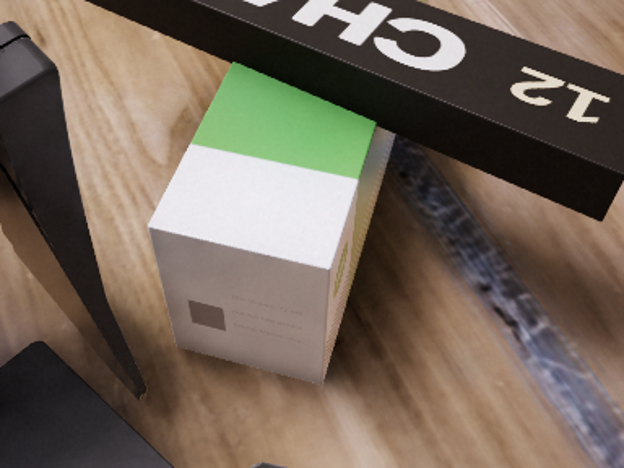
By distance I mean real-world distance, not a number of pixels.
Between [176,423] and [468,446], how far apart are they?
0.339 ft

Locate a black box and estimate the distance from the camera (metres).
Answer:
[446, 104], 0.241 metres

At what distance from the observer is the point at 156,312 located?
30.1 cm

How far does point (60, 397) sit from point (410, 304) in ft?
0.447

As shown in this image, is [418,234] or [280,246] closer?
[280,246]

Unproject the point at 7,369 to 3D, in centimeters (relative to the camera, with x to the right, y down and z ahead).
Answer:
(-11.0, 4.9, 27.4)

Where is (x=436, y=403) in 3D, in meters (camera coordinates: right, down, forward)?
(0.045, 0.062, 0.280)

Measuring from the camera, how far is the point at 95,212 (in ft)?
1.087

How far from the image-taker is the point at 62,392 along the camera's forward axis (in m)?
0.269

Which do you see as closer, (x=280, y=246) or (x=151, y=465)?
(x=280, y=246)

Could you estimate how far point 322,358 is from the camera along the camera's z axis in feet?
0.875

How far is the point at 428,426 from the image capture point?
0.274m

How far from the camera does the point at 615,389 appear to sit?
0.935ft

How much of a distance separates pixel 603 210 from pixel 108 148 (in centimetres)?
22.1

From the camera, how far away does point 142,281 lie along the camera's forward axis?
30.9 cm

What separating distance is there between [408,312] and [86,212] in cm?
14.5

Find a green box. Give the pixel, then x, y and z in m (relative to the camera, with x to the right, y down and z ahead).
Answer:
(277, 290), at (-0.011, 0.018, 0.241)

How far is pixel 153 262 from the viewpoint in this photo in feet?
1.035

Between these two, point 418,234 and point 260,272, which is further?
point 418,234
